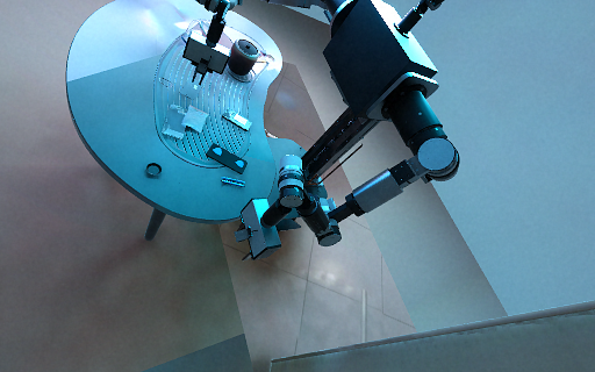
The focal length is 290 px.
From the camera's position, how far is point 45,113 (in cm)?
144.4

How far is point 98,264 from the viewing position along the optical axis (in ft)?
4.071

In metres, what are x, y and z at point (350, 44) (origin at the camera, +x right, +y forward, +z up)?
(0.188, 1.039, 0.503)

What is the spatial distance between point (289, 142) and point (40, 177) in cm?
123.4

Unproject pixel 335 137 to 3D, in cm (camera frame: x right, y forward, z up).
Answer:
(18.9, 146.3, 24.2)

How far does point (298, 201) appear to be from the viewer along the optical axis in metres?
0.654

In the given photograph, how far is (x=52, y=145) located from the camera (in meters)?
1.385

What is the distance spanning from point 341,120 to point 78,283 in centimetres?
133.5

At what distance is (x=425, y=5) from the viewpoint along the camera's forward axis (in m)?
0.897

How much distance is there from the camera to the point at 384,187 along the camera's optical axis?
848 millimetres

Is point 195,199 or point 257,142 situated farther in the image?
point 257,142

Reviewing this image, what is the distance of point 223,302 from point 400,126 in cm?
114.4

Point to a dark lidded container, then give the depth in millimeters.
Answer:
[244, 59], 1234 millimeters

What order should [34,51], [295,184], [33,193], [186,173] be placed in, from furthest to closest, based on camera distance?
[34,51] → [33,193] → [186,173] → [295,184]

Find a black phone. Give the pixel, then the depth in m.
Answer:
[226, 157], 1.029 m

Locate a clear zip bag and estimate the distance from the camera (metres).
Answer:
(196, 122), 1.041 metres

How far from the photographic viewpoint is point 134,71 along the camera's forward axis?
1.021 m

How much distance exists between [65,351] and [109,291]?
234 mm

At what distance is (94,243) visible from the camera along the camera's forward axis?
1273mm

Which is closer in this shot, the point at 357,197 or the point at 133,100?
the point at 357,197
